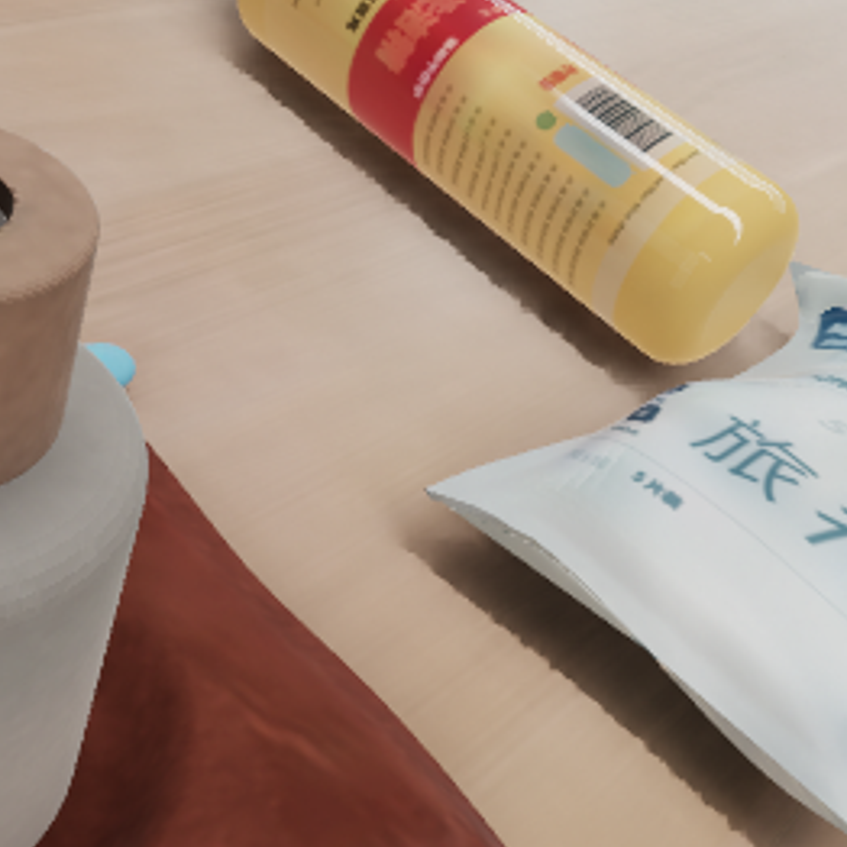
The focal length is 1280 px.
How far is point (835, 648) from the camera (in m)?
0.263
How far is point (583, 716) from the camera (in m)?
0.267
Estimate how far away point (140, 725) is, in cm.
22.0
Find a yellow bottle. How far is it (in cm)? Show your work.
Location: (573, 172)
Endpoints: (449, 193), (570, 42)
Span in pixels = sqrt((570 - 449)**2 + (193 - 42)**2) = 193 px
True span ~ 5.7 cm
Distance from the camera = focal length * true span / span in pixels = 1280 * 5.7 / 193 = 37.8 cm
